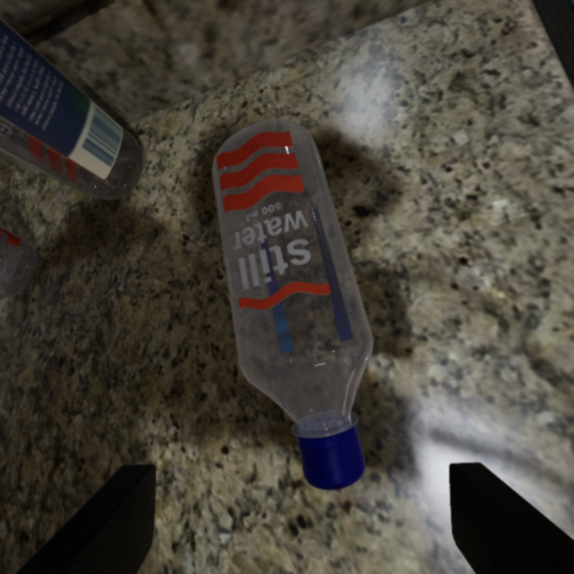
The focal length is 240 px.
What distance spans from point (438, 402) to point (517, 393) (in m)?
0.037

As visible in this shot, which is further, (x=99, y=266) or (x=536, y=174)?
(x=99, y=266)

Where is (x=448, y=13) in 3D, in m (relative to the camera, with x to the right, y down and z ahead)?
(0.118, -0.199, 0.173)

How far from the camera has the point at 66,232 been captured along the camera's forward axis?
0.240 meters

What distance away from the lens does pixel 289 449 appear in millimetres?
146

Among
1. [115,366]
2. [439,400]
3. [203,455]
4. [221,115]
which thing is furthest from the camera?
[221,115]

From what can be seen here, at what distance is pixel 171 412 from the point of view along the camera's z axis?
17.2 centimetres

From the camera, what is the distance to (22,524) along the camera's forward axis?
18.8cm

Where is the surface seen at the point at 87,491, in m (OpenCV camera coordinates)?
(-0.150, 0.153, 0.178)

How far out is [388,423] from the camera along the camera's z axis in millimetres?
135

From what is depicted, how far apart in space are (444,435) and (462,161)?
0.163m

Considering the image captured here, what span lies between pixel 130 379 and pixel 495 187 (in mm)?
285

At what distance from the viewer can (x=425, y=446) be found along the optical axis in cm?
12.8

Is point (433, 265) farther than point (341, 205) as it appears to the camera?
No

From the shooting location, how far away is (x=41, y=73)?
0.149 m

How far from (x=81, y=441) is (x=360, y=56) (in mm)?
376

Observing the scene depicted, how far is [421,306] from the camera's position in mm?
142
